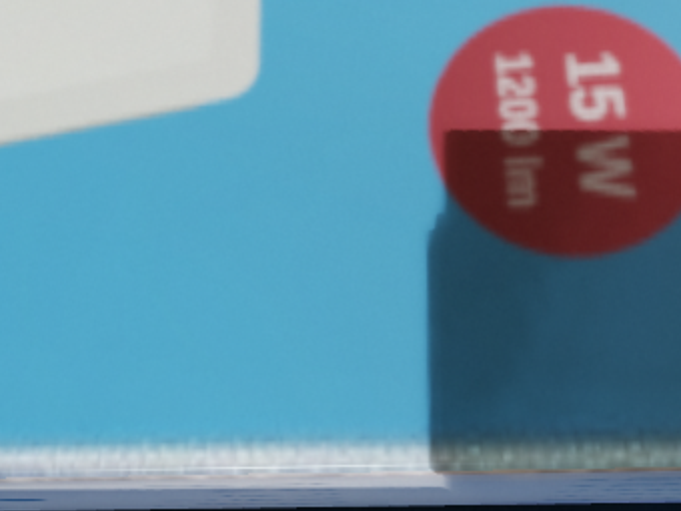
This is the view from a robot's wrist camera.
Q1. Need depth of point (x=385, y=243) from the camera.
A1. 8.9 cm

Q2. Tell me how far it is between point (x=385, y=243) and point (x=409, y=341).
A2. 1.0 cm

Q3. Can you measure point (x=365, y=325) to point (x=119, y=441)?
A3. 2.5 cm

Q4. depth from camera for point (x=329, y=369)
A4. 8.5 cm

